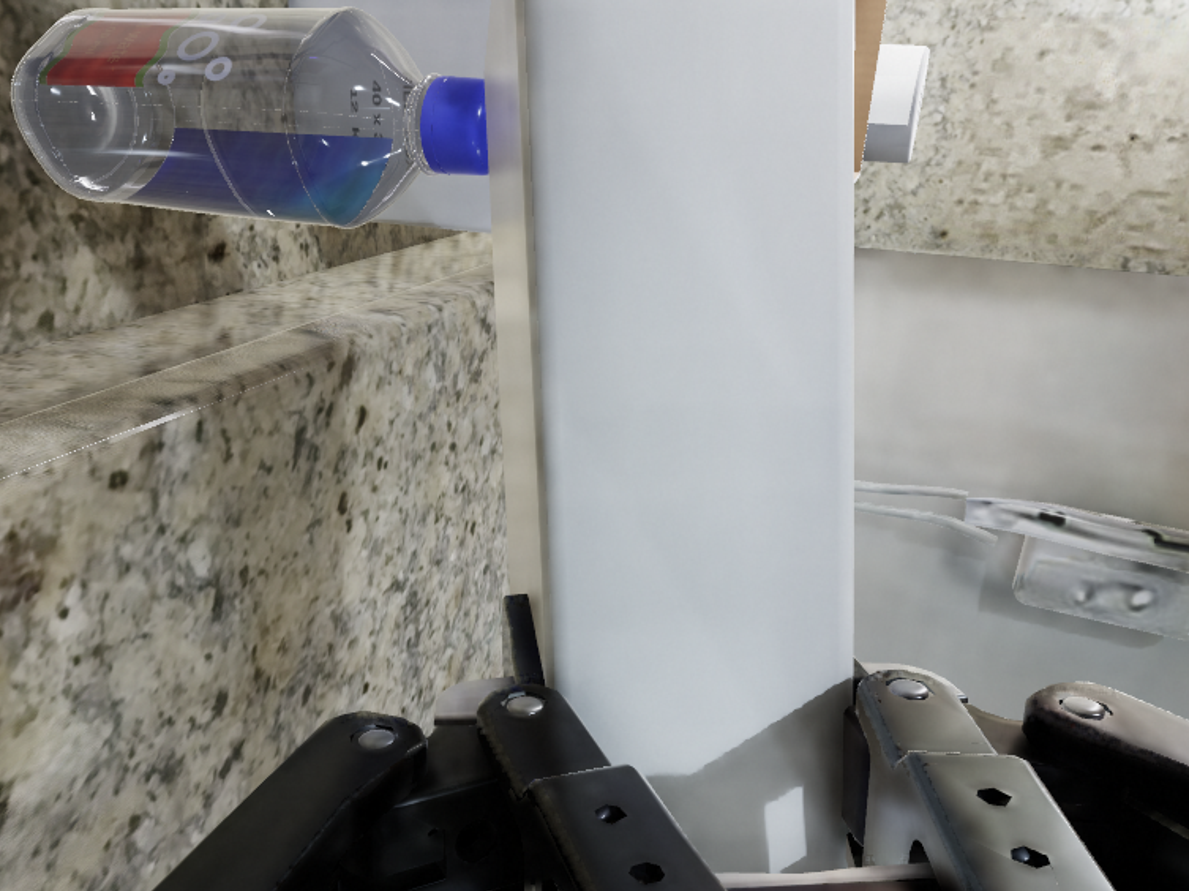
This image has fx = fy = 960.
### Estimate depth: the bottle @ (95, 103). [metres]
0.329 m

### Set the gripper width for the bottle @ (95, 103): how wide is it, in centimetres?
6.9 cm

